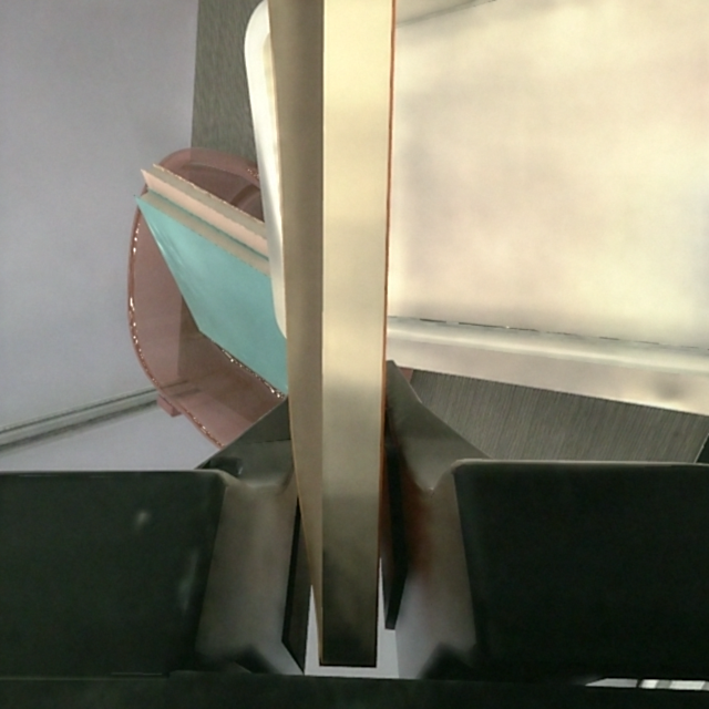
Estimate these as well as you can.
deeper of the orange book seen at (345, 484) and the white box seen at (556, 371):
the white box
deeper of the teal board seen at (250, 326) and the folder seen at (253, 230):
the teal board
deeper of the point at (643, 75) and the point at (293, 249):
the point at (643, 75)
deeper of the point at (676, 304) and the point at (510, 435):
the point at (510, 435)
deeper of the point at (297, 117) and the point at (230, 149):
the point at (230, 149)
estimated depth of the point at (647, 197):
22.8 cm
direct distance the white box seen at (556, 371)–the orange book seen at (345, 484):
19.5 cm
